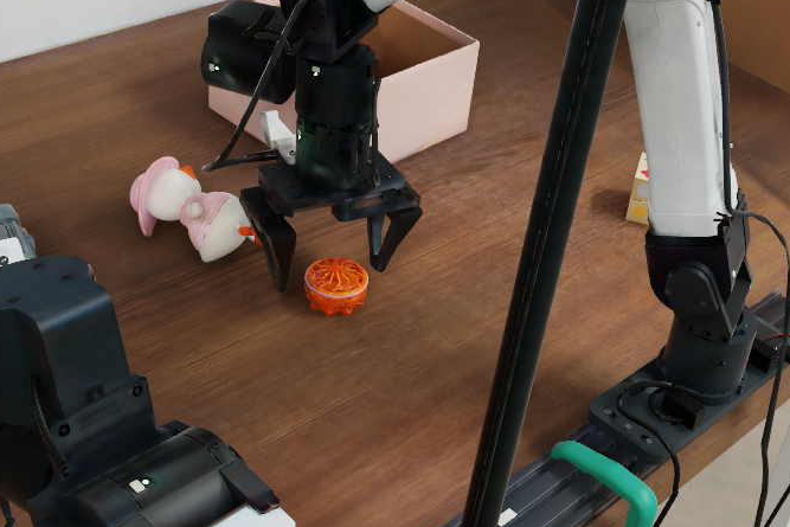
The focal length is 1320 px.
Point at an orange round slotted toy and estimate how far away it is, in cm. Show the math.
Location: (331, 275)
Edges: (304, 286), (366, 286)
Span in the image = 366 - 304 = 62 px
Real span ≈ 5.1 cm
Depth = focal length * real span / span in the image = 1320 * 5.1 / 62 = 108.6 cm
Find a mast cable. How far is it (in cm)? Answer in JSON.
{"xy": [563, 149], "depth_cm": 67.3}
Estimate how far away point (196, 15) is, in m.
1.474
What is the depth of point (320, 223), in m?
1.196
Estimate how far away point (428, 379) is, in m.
1.049
